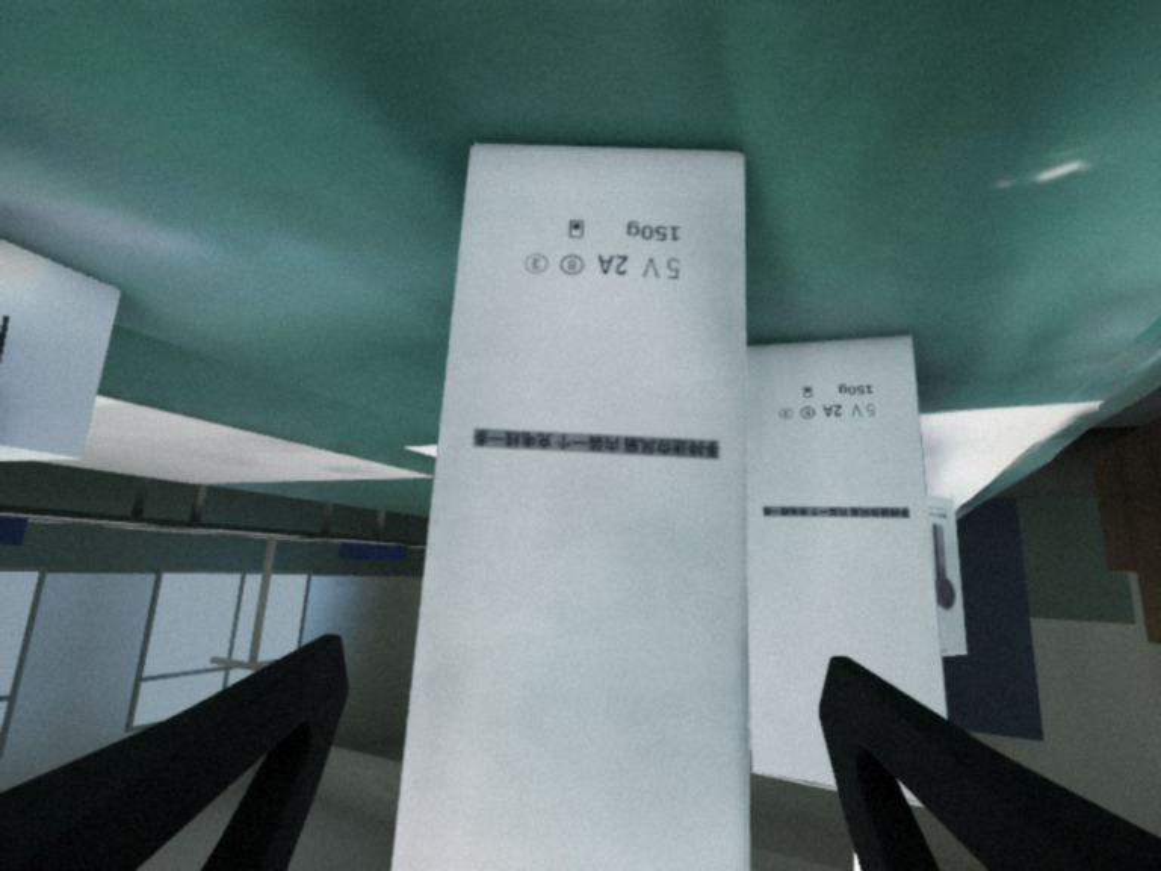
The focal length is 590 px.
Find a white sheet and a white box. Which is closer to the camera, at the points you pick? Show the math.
White sheet: at (971, 437), depth ≈ 41.4 cm
White box: at (614, 691), depth ≈ 11.7 cm
Compare the depths: 11.7 < 41.4
Answer: white box
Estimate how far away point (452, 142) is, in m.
0.148
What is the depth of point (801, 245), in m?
0.186
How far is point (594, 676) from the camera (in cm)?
11.8
